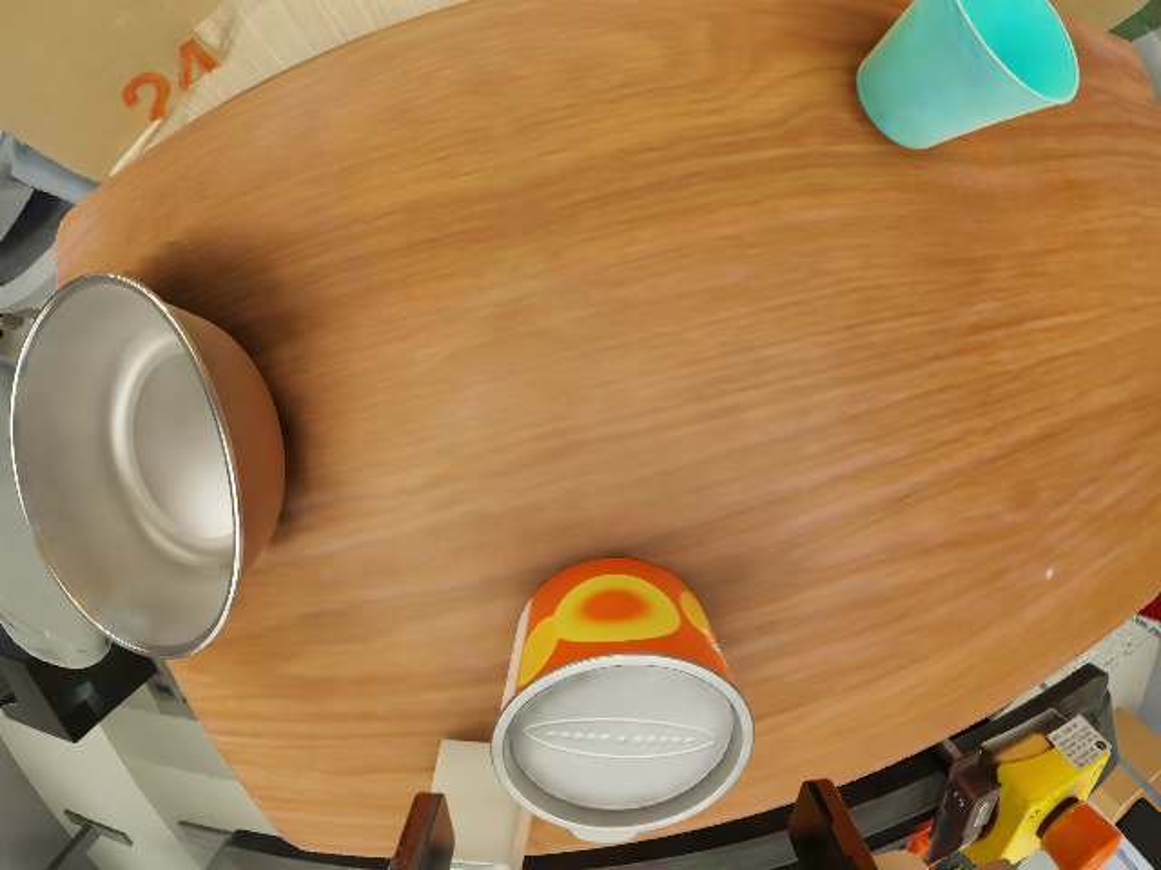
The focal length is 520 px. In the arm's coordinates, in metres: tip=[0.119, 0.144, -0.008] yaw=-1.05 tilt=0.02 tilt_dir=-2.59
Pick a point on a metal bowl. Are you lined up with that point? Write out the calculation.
Metal bowl: at (140, 501)
Going straight down, the gripper lands at: (622, 770)
Gap right in the picture ≈ -0.188 m
Gap up in the picture ≈ 0.057 m
Picture right, in the arm's axes = (cos(yaw), sin(yaw)) = (cos(-1.05), sin(-1.05)) = (0.498, -0.867)
Picture up, in the arm's axes = (-sin(yaw), cos(yaw)) = (0.867, 0.498)
Move = gap right * picture right + gap up * picture up = -0.188 * (0.498, -0.867) + 0.057 * (0.867, 0.498) = (-0.044, 0.191) m
Goal = tip + move = (0.119, 0.144) + (-0.044, 0.191) = (0.075, 0.335) m
Length of the move = sqrt((-0.044)^2 + 0.191^2) = 0.196 m
Lined up (within 0.02 m)? 0.196 >= 0.02, so no
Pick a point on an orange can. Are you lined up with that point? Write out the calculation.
Orange can: at (644, 604)
Going straight down, the gripper lands at: (622, 770)
Gap right in the picture ≈ 0.006 m
Gap up in the picture ≈ 0.044 m
Picture right, in the arm's axes = (cos(yaw), sin(yaw)) = (cos(-1.05), sin(-1.05)) = (0.498, -0.867)
Picture up, in the arm's axes = (-sin(yaw), cos(yaw)) = (0.867, 0.498)
Move = gap right * picture right + gap up * picture up = 0.006 * (0.498, -0.867) + 0.044 * (0.867, 0.498) = (0.041, 0.017) m
Goal = tip + move = (0.119, 0.144) + (0.041, 0.017) = (0.160, 0.161) m
Length of the move = sqrt(0.041^2 + 0.017^2) = 0.044 m
Lined up (within 0.02 m)? 0.044 >= 0.02, so no
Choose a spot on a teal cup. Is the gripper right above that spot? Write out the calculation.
Teal cup: at (1013, 46)
Going straight down, the gripper lands at: (622, 770)
Gap right in the picture ≈ 0.121 m
Gap up in the picture ≈ 0.212 m
Picture right, in the arm's axes = (cos(yaw), sin(yaw)) = (cos(-1.05), sin(-1.05)) = (0.498, -0.867)
Picture up, in the arm's axes = (-sin(yaw), cos(yaw)) = (0.867, 0.498)
Move = gap right * picture right + gap up * picture up = 0.121 * (0.498, -0.867) + 0.212 * (0.867, 0.498) = (0.244, 0.001) m
Goal = tip + move = (0.119, 0.144) + (0.244, 0.001) = (0.363, 0.145) m
Length of the move = sqrt(0.244^2 + 0.001^2) = 0.244 m
Lined up (within 0.02 m)? 0.244 >= 0.02, so no
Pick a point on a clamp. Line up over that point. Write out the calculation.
Clamp: at (964, 812)
Going straight down, the gripper lands at: (622, 770)
Gap right in the picture ≈ 0.172 m
Gap up in the picture ≈ -0.095 m
Picture right, in the arm's axes = (cos(yaw), sin(yaw)) = (cos(-1.05), sin(-1.05)) = (0.498, -0.867)
Picture up, in the arm's axes = (-sin(yaw), cos(yaw)) = (0.867, 0.498)
Move = gap right * picture right + gap up * picture up = 0.172 * (0.498, -0.867) + (-0.095) * (0.867, 0.498) = (0.003, -0.196) m
Goal = tip + move = (0.119, 0.144) + (0.003, -0.196) = (0.122, -0.052) m
Length of the move = sqrt(0.003^2 + (-0.196)^2) = 0.196 m
Lined up to begin with (within 0.02 m)? 0.196 >= 0.02, so no
